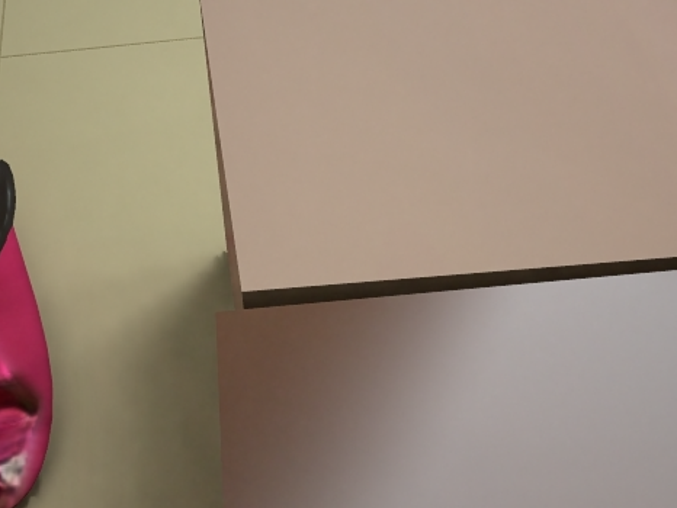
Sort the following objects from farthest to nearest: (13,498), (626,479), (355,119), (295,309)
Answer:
(13,498) > (355,119) > (295,309) > (626,479)

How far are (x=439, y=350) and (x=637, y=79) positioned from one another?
0.18 metres

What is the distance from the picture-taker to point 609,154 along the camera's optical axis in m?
0.44

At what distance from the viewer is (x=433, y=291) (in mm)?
397

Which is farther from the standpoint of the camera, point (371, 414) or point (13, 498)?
point (13, 498)

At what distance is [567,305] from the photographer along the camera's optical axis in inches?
14.96

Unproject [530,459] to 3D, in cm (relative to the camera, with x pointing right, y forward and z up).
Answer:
(5.9, 33.3, -6.3)

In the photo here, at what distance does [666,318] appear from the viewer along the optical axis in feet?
1.23

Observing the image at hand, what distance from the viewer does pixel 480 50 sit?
49.6cm

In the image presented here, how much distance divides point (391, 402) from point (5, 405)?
26.7 cm

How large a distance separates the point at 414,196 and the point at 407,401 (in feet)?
0.33

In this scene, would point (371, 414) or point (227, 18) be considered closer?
point (371, 414)

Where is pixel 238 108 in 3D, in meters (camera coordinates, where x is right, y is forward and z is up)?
(-0.042, 0.466, 0.062)

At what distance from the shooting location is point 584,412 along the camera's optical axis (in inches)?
13.62

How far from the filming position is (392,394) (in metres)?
0.35

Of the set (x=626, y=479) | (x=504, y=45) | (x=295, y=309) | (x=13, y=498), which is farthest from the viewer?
(x=13, y=498)

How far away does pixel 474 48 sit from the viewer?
1.631ft

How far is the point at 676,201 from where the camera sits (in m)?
0.42

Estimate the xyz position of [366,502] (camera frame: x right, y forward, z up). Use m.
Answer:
(0.008, 0.322, -0.074)

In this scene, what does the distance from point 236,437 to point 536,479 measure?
93 mm

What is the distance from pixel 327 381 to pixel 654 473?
105 millimetres

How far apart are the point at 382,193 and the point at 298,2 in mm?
147

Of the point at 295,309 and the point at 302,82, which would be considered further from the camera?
the point at 302,82
